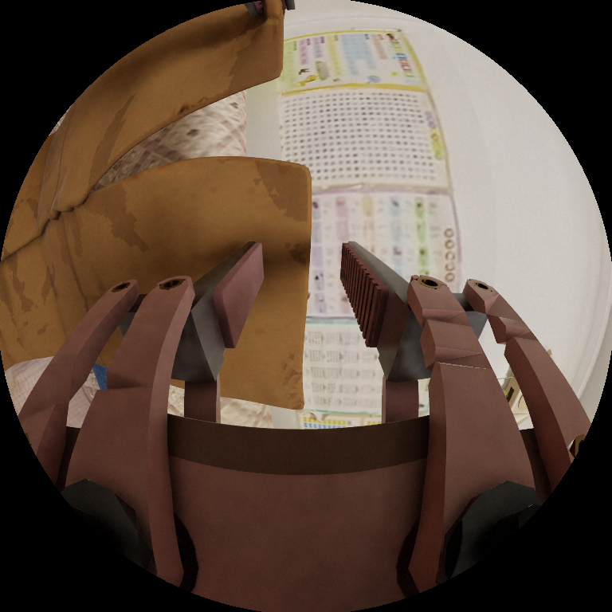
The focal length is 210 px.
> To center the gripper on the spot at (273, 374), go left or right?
left
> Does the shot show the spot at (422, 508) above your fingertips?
no
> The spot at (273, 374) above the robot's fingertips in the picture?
no
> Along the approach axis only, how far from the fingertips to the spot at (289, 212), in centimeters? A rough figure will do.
2 cm
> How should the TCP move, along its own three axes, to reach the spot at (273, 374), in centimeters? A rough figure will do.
left: 2 cm / down: 10 cm / forward: 1 cm
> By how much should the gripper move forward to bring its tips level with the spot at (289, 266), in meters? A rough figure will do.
0.03 m
